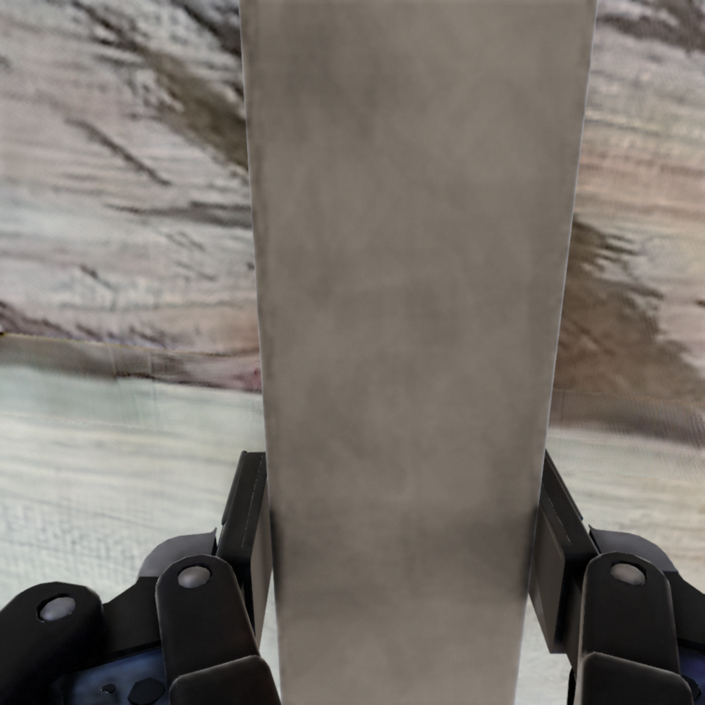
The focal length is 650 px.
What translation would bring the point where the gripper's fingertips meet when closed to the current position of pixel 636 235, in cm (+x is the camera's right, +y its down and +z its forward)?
(6.5, -5.9, 2.1)

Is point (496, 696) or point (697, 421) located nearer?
point (496, 696)

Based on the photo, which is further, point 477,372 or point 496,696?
point 496,696

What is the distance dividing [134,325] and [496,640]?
11.9cm

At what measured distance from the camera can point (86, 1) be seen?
0.15 metres

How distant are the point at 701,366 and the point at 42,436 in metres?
0.19

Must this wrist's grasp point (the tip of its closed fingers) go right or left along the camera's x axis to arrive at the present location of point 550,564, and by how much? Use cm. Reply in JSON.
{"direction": "right", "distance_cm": 2.6}

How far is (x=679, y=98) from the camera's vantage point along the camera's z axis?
156mm

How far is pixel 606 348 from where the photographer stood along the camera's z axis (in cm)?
17.9

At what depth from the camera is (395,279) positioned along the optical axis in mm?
102

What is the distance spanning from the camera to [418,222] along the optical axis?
3.88 inches

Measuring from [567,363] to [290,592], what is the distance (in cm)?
10.1

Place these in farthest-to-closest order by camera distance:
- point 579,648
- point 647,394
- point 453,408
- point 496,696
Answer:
point 647,394, point 496,696, point 453,408, point 579,648

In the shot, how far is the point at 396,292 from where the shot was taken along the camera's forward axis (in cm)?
10.2

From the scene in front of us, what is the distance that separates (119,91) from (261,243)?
8.3 centimetres

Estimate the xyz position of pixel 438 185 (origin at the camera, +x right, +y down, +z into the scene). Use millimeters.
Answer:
(13, -25, 96)

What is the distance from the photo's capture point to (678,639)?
93mm

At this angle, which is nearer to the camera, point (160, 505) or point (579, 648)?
point (579, 648)

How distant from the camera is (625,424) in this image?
0.617ft

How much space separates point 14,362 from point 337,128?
131mm

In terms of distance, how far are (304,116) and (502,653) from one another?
10.7 cm

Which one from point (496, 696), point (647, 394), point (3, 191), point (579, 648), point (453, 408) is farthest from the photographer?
point (647, 394)

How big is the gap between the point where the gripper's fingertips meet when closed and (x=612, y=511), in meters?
0.09

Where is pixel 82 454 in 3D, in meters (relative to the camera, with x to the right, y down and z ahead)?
(-0.079, 0.030, 0.191)

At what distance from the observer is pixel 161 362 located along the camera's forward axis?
0.591 feet

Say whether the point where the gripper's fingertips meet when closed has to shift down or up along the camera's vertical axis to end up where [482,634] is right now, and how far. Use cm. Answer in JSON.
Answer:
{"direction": "down", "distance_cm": 2.7}

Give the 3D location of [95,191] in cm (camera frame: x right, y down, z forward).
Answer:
(-6.5, -4.0, 16.3)
